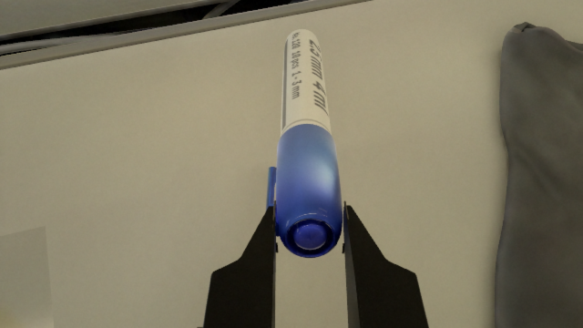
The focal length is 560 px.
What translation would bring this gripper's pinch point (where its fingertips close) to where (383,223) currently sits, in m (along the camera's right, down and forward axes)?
(0.045, 0.021, 0.153)

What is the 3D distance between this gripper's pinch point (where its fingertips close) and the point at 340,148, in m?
0.18

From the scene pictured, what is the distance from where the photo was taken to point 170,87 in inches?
13.25

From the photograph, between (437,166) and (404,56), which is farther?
(404,56)

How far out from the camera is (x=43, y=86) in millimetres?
333

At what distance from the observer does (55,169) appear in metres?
0.31

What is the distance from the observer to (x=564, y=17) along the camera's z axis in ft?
1.23

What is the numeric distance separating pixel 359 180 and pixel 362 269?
7.84 inches

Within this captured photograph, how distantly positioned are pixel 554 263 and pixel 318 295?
122 millimetres

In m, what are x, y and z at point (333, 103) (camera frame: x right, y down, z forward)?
(0.025, -0.036, 0.336)

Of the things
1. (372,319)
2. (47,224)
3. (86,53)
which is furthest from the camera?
(86,53)

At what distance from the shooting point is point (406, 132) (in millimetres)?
329

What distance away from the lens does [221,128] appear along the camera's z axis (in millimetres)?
325

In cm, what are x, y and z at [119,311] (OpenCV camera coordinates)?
(-8.4, 7.2, 27.4)

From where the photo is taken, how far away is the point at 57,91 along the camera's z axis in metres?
0.33

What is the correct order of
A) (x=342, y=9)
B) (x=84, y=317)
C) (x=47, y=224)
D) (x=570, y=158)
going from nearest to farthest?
1. (x=84, y=317)
2. (x=47, y=224)
3. (x=570, y=158)
4. (x=342, y=9)

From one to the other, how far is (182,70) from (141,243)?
11.2 cm

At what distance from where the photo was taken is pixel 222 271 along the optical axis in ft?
0.38

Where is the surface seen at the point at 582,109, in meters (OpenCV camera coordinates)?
(0.173, -0.032, 0.333)

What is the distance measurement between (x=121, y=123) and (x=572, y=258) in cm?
25.6

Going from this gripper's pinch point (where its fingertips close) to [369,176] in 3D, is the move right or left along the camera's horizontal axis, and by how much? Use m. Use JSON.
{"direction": "right", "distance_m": 0.039}

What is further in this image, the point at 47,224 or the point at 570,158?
the point at 570,158

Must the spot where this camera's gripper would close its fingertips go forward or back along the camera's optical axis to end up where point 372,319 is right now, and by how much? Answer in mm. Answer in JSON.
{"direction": "back", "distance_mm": 45}

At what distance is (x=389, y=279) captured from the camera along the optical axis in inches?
4.43

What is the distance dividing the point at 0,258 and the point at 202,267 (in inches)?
4.02

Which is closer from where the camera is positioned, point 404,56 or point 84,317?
point 84,317

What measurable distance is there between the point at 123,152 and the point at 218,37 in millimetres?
97
